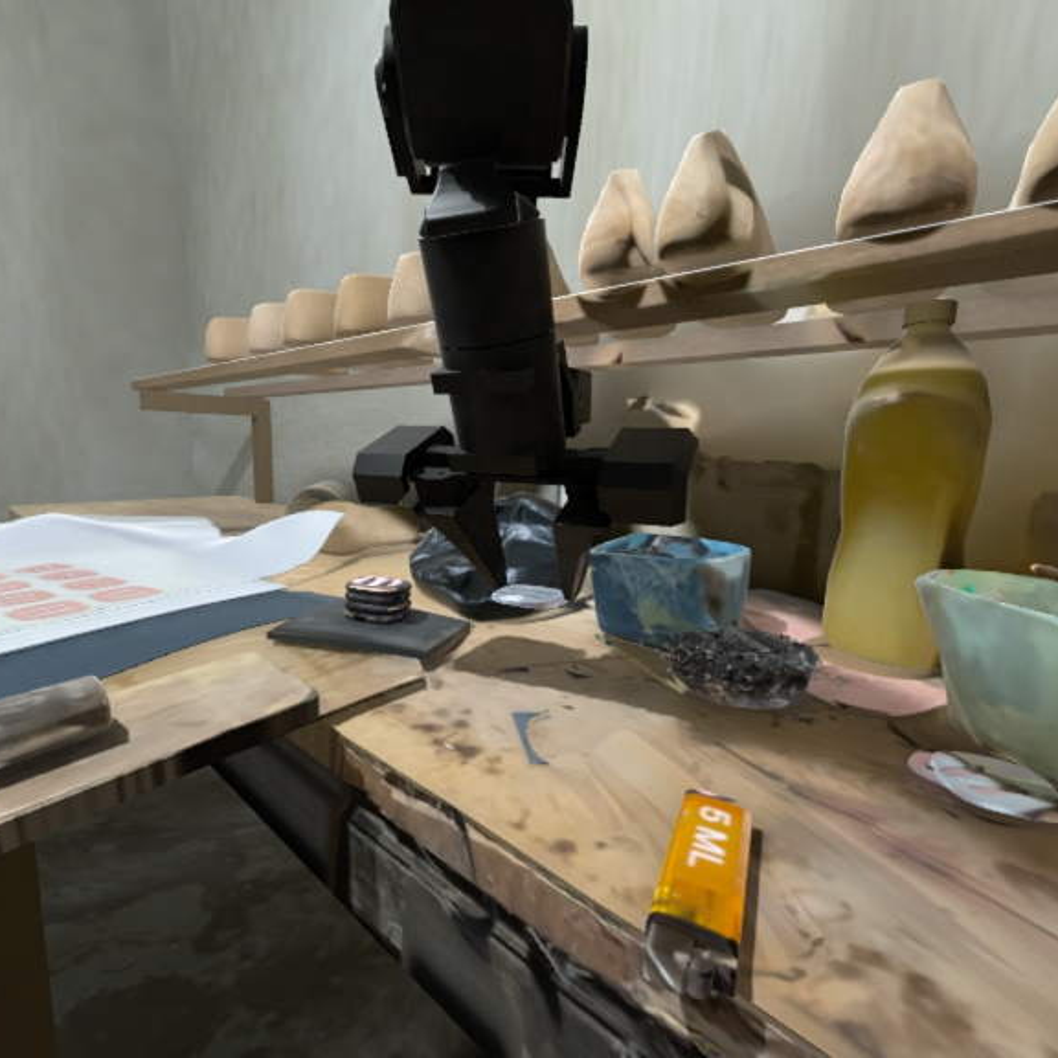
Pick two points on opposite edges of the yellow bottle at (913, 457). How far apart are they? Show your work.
True size ≈ 25.1 cm
Edges: (879, 662), (940, 299)
Size in pixels = sqrt((940 - 879)^2 + (662 - 299)^2) = 368 px
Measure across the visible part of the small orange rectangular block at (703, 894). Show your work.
True size ≈ 2.7 cm
Edges: (656, 890), (743, 898)
Size in pixels = sqrt((743 - 656)^2 + (898 - 890)^2) = 87 px
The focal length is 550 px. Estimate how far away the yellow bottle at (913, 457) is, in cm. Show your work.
Depth = focal length * true size / size in pixels = 550 * 25.1 / 368 = 37.5 cm
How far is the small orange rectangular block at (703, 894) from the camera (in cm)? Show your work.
Depth = focal length * true size / size in pixels = 550 * 2.7 / 87 = 17.1 cm
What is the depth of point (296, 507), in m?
0.749
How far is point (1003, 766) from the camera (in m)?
0.257
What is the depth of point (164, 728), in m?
0.234
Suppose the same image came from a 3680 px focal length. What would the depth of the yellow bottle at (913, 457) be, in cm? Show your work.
Depth = focal length * true size / size in pixels = 3680 * 25.1 / 368 = 251.0 cm
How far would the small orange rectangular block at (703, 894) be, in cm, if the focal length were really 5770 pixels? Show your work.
Depth = focal length * true size / size in pixels = 5770 * 2.7 / 87 = 179.1 cm
